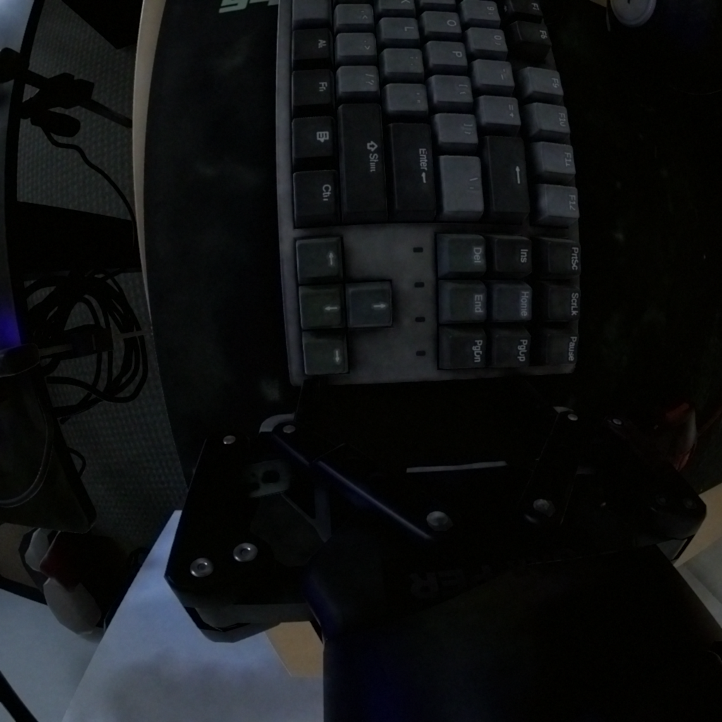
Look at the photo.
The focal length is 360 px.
Of the spot at pixel (280, 173) and the spot at pixel (151, 646), which one is farther from the camera?
A: the spot at pixel (151, 646)
B: the spot at pixel (280, 173)
-> A
What distance is the spot at pixel (321, 308) from the camera at?
A: 3.4 inches
B: 2.2 inches
C: 5.4 inches
D: 1.4 inches
-> C
Need depth of the spot at pixel (92, 351) from the camera.
A: 18.5 inches
B: 62.9 inches
C: 34.1 inches
D: 10.1 inches
-> D
So is the spot at pixel (311, 549) further from the camera than 20 inches, would you say?
A: Yes
B: No
-> B
What's the 3D distance the spot at pixel (321, 308) to the spot at pixel (257, 176)?
A: 2.9 inches
B: 1.6 inches
C: 5.5 inches
-> A
distance from camera to the spot at pixel (257, 176)?
A: 3.1 inches
B: 5.9 inches
C: 1.6 inches
-> B
